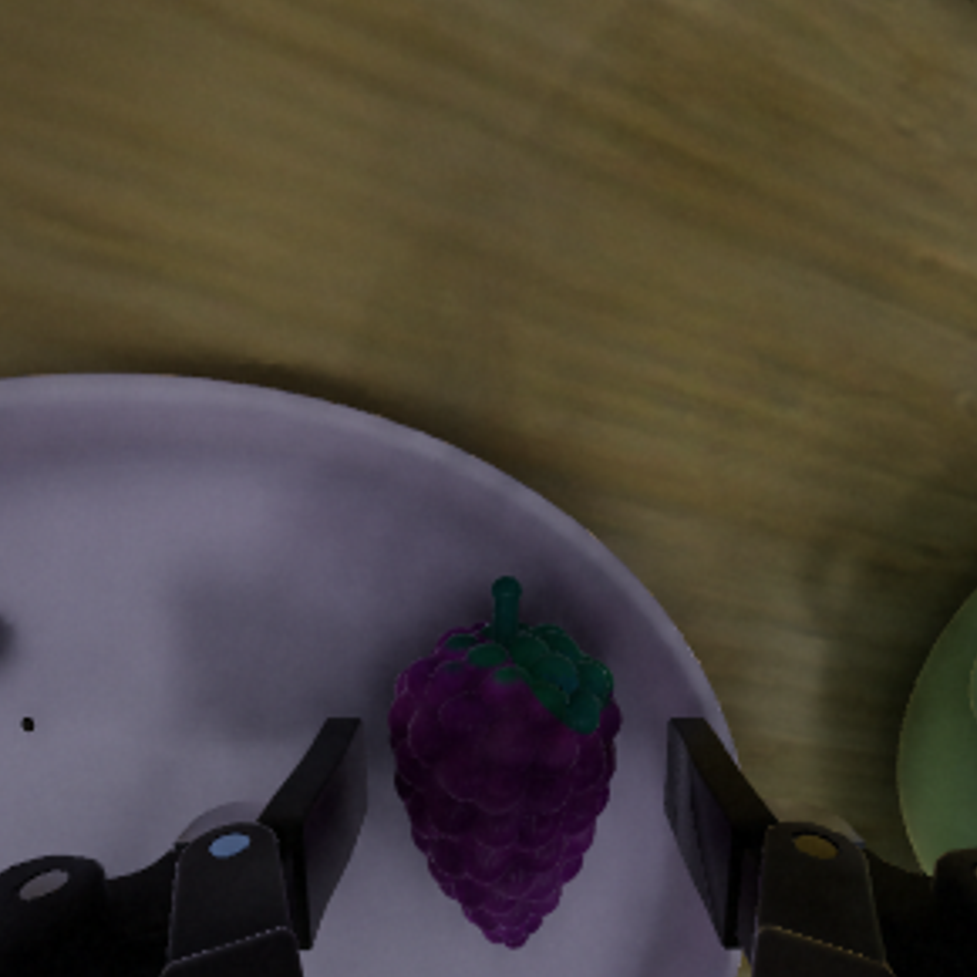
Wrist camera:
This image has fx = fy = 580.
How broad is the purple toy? About 52 mm.
